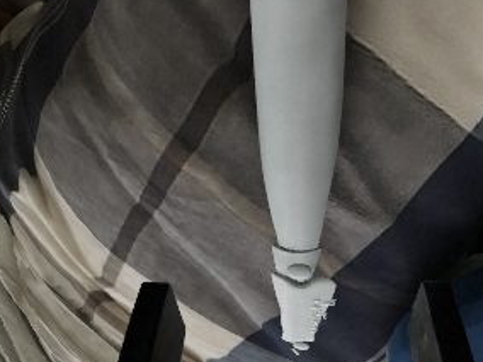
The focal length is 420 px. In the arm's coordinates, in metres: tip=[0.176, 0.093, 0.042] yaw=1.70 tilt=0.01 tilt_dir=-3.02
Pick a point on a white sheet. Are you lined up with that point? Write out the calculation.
White sheet: at (29, 344)
Spot straight below the gripper: (297, 182)
Offset right in the picture ~ -0.199 m
Offset up in the picture ~ -0.163 m
Picture right, in the arm's axes = (cos(yaw), sin(yaw)) = (cos(1.70), sin(1.70)) = (-0.129, 0.992)
Picture up, in the arm's axes = (-sin(yaw), cos(yaw)) = (-0.992, -0.129)
Move = offset right * picture right + offset up * picture up = -0.199 * (-0.129, 0.992) + (-0.163) * (-0.992, -0.129) = (0.187, -0.176) m
Goal = tip + move = (0.176, 0.093) + (0.187, -0.176) = (0.363, -0.083) m
Length of the move = sqrt(0.187**2 + (-0.176)**2) = 0.257 m
Lined up (within 0.02 m)? 0.257 >= 0.02, so no
